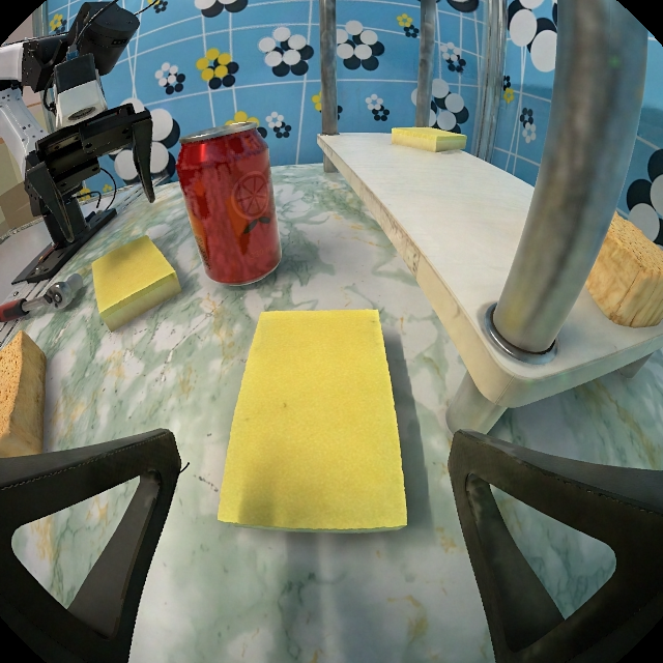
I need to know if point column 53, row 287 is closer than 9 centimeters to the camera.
nope
